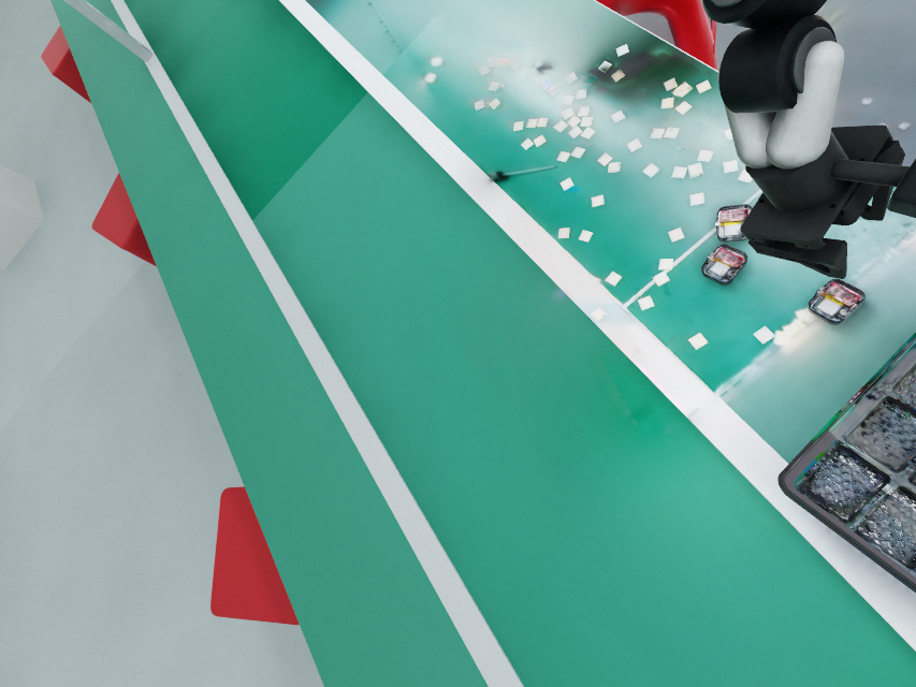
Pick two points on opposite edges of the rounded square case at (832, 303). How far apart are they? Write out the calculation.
Actual size: about 4.7 cm
Opposite edges: (818, 317), (851, 285)
Size in the image = sqrt((851 - 818)^2 + (317 - 285)^2) = 46 px
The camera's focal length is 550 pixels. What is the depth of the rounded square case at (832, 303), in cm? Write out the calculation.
Distance = focal length * actual size / size in the image = 550 * 4.7 / 46 = 56.2 cm
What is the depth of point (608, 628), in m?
0.631
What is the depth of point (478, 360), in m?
0.804
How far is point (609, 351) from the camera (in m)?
0.712
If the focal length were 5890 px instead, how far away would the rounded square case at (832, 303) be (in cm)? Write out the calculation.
Distance = focal length * actual size / size in the image = 5890 * 4.7 / 46 = 601.8 cm
